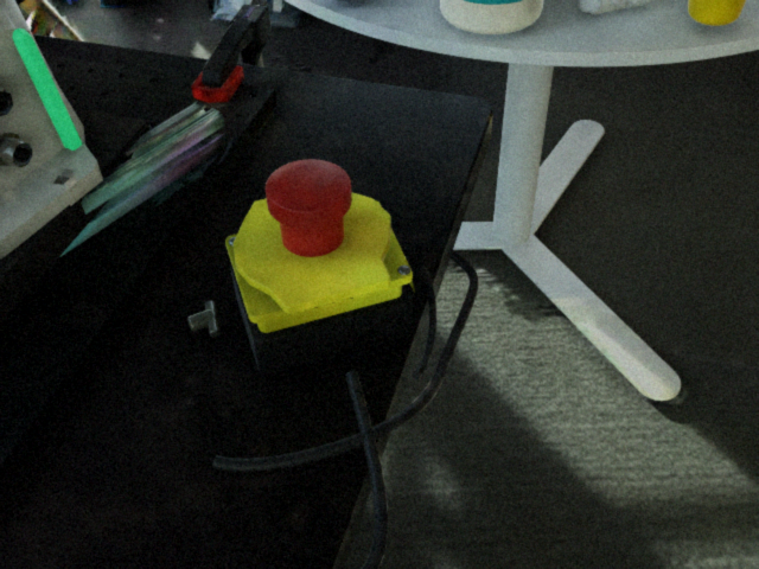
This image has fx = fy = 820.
A gripper closing on the stop button located at (317, 248) needs an opening of about 80 mm.
The stop button located at (317, 248) lies at roughly 377 mm from the camera.
